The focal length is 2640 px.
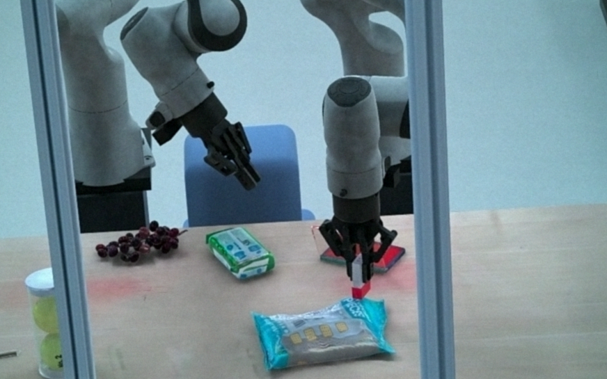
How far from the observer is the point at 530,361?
164.50 inches

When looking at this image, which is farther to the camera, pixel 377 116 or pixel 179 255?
pixel 179 255

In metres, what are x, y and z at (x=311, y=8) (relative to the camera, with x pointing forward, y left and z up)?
(4.619, -0.014, 0.317)

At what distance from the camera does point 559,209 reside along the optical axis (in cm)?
461.4

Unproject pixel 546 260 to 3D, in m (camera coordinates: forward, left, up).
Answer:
(4.459, -0.411, -0.120)

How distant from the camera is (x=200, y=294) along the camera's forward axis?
441.9 cm

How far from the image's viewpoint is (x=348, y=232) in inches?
166.27

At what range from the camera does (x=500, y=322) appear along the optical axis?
14.070 feet

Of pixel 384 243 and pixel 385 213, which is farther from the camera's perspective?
pixel 385 213

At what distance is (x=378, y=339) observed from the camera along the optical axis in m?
4.231

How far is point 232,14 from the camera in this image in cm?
434.7

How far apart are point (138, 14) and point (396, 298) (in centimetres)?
64.1

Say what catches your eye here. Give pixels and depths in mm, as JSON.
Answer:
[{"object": "green wipes pack", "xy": [241, 250], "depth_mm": 4467}, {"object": "blue snack bag", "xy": [330, 337], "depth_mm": 4214}, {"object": "white stamp", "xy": [357, 286], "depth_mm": 4269}]

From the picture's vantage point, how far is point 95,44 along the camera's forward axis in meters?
4.611

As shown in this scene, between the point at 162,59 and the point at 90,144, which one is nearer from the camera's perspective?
the point at 162,59

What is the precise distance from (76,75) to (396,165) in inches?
23.63

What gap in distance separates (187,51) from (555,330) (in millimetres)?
777

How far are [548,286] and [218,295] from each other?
550 millimetres
